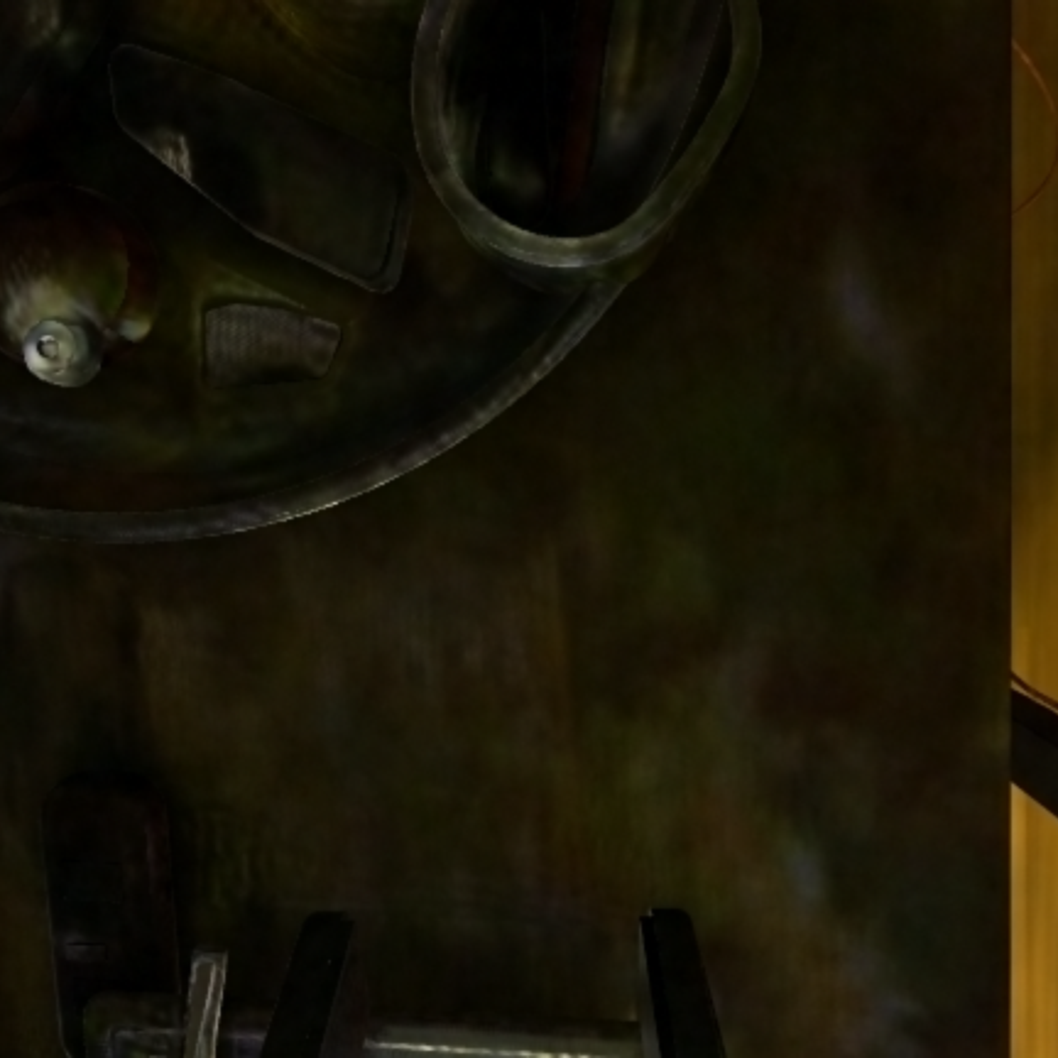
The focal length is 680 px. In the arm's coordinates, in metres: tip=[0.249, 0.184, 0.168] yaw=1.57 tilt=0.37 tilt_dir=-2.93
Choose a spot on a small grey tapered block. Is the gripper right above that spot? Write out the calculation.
Small grey tapered block: at (292, 339)
Spot straight below the gripper: (541, 717)
Error right in the picture ≈ -0.063 m
Error up in the picture ≈ 0.105 m
Picture right, in the arm's axes = (cos(yaw), sin(yaw)) = (cos(1.57), sin(1.57)) = (0.001, 1.000)
Picture up, in the arm's axes = (-sin(yaw), cos(yaw)) = (-1.000, 0.001)
Move = error right × picture right + error up × picture up = -0.063 × (0.001, 1.000) + 0.105 × (-1.000, 0.001) = (-0.105, -0.063) m
Goal = tip + move = (0.249, 0.184) + (-0.105, -0.063) = (0.144, 0.121) m
Length of the move = √((-0.105)² + (-0.063)²) = 0.122 m
Lined up (within 0.02 m)? 0.122 ≥ 0.02, so no
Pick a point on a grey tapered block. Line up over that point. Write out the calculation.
Grey tapered block: at (246, 153)
Spot straight below the gripper: (541, 717)
Error right in the picture ≈ -0.069 m
Error up in the picture ≈ 0.148 m
Picture right, in the arm's axes = (cos(yaw), sin(yaw)) = (cos(1.57), sin(1.57)) = (0.001, 1.000)
Picture up, in the arm's axes = (-sin(yaw), cos(yaw)) = (-1.000, 0.001)
Move = error right × picture right + error up × picture up = -0.069 × (0.001, 1.000) + 0.148 × (-1.000, 0.001) = (-0.148, -0.069) m
Goal = tip + move = (0.249, 0.184) + (-0.148, -0.069) = (0.101, 0.115) m
Length of the move = √((-0.148)² + (-0.069)²) = 0.163 m
Lined up already (within 0.02 m)? 0.163 ≥ 0.02, so no
